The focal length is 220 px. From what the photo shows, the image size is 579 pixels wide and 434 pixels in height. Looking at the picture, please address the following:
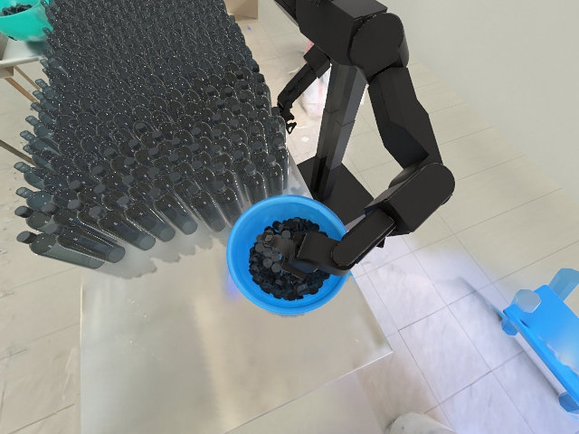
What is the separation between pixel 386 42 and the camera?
50.2 cm

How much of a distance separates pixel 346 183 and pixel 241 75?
3.445 ft

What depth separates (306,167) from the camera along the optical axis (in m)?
1.676

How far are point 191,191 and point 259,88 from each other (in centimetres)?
44.6

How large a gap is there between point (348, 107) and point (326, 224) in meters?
0.521

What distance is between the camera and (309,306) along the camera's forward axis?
523mm

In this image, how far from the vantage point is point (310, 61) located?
1024 millimetres

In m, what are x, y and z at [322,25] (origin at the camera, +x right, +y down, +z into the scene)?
(0.094, -0.542, 0.618)

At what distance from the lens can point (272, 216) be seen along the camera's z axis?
2.363ft

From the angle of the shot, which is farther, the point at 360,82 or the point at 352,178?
the point at 352,178

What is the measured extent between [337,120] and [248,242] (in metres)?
0.671

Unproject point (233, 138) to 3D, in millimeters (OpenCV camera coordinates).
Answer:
(-166, -234, 652)

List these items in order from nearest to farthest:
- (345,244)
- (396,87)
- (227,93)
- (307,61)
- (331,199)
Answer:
(345,244) → (396,87) → (227,93) → (307,61) → (331,199)

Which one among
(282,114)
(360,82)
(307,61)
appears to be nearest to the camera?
(360,82)

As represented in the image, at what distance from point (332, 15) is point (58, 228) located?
2.863ft

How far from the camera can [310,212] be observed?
697mm

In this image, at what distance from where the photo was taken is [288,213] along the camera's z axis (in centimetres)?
72.7

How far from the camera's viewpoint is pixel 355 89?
816 millimetres

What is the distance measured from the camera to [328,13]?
1.899 feet

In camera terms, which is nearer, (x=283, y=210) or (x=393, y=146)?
(x=393, y=146)

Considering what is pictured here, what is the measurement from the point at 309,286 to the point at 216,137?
51.6cm

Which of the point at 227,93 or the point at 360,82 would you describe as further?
the point at 360,82

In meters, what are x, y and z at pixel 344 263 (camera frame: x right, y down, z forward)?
(0.103, 0.087, 0.409)
